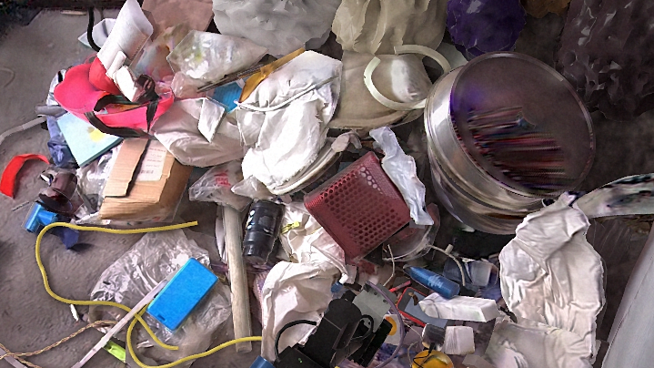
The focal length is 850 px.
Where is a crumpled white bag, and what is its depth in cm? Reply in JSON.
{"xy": [292, 151], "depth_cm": 165.1}
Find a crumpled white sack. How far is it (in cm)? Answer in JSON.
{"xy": [550, 337], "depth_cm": 157.5}
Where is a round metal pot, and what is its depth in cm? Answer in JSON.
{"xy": [528, 112], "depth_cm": 147.3}
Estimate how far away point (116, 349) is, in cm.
168.5
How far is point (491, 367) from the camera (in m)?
1.541
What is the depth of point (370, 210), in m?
1.593
